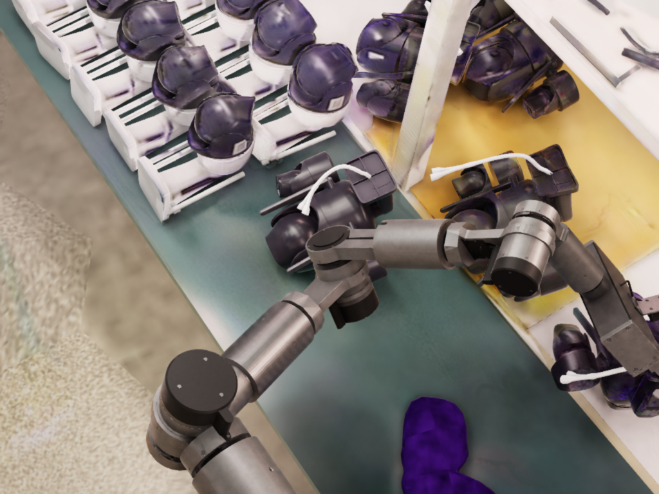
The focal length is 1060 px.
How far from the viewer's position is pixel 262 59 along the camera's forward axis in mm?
1663

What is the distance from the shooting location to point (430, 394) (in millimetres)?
1504

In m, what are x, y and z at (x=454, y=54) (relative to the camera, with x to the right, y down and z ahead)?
(0.164, -0.251, 1.384)

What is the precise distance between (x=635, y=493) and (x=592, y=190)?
48.0cm

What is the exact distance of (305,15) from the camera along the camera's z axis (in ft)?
5.344

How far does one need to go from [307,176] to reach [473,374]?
0.379 metres

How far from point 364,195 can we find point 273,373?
36.3cm

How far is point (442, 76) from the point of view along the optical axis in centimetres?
141.1

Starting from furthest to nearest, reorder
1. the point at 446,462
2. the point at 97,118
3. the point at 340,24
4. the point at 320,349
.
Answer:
the point at 340,24, the point at 97,118, the point at 320,349, the point at 446,462

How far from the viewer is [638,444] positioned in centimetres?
148.9

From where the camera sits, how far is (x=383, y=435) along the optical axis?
1.472 m

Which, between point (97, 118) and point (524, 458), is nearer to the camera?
point (524, 458)

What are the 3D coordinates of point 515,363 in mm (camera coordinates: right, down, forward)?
(269, 169, 1534)

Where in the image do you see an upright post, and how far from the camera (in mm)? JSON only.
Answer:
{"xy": [434, 62], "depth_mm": 1376}

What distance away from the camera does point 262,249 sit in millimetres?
1597

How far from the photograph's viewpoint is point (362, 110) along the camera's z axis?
1728 mm

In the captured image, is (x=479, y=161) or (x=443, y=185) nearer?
(x=479, y=161)

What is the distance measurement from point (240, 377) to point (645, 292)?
2.328 ft
